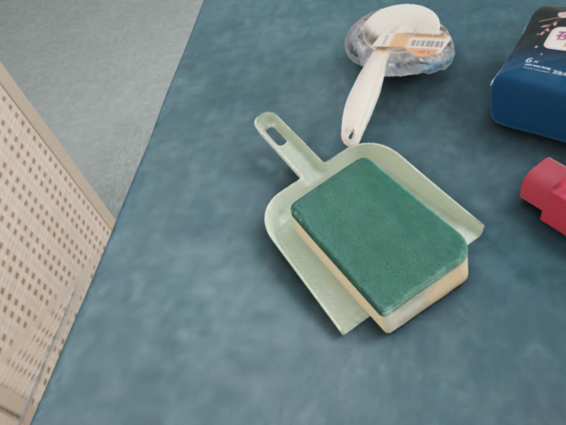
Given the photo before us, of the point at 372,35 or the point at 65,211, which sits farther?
the point at 65,211

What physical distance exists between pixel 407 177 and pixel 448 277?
0.319ft

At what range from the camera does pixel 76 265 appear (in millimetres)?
1056

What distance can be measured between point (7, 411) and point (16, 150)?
429mm

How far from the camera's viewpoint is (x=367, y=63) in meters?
0.43

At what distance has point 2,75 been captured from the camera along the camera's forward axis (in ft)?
2.91

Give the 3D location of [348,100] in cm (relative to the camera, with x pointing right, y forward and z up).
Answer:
(4.9, 40.7, 8.4)

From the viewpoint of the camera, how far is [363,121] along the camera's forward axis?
15.37 inches

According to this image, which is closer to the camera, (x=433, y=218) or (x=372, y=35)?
(x=433, y=218)

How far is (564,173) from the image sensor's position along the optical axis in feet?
1.17

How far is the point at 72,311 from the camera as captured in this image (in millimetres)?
1022

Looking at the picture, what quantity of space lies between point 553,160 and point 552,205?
1.27 inches

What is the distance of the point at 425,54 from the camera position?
42.2 centimetres

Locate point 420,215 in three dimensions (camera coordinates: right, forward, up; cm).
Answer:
(8.8, 35.5, -0.2)

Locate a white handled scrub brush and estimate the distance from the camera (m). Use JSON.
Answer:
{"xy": [379, 55], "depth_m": 0.435}

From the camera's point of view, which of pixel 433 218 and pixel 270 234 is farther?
pixel 270 234

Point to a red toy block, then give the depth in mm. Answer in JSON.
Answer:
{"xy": [565, 188], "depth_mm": 348}

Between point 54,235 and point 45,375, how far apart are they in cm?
25.3

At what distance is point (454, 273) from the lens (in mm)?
338
